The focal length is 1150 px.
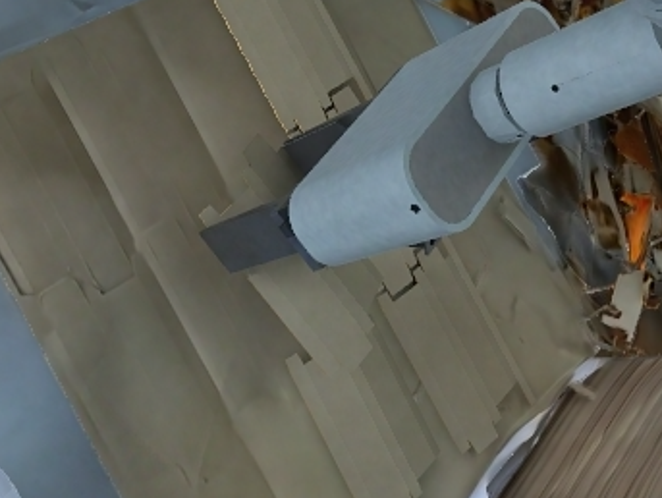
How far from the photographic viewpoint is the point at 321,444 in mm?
752

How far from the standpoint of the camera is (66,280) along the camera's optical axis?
660mm

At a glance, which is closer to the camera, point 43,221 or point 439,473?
point 43,221

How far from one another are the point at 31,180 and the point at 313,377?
22.3 centimetres

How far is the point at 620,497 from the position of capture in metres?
0.77

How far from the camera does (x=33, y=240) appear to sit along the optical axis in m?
0.65

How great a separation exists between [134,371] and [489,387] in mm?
286

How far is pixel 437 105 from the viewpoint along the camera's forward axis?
0.52 m

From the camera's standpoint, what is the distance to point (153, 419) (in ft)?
2.23

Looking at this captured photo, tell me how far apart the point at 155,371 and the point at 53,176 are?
0.426 ft

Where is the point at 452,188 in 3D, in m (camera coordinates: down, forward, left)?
(-0.027, 0.510, -0.053)

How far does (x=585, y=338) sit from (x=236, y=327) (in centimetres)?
33.4

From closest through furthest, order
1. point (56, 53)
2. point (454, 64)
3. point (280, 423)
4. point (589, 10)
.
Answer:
point (454, 64)
point (56, 53)
point (280, 423)
point (589, 10)

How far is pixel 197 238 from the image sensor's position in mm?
722

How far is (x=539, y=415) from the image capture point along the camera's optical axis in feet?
2.88

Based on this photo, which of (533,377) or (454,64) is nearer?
(454,64)

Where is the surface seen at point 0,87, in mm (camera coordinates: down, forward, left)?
(-93, 656, 192)

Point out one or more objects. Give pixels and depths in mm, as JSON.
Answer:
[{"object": "cardboard blank", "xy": [385, 454], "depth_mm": 772}]
